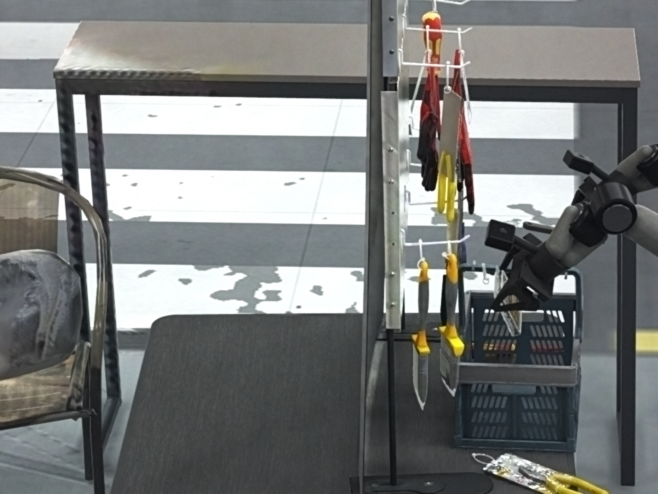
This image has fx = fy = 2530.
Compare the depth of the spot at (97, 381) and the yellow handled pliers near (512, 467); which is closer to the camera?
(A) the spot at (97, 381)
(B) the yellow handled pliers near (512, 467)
B
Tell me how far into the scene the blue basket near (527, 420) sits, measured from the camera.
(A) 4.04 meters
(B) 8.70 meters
A
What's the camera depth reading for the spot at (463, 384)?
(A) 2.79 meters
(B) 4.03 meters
B
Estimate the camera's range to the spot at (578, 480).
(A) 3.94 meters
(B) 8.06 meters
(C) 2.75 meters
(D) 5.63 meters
A
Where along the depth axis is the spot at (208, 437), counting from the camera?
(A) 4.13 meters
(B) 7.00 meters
A
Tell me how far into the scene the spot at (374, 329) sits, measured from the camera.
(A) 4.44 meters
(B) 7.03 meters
A
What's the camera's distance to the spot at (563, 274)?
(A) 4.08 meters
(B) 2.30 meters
A
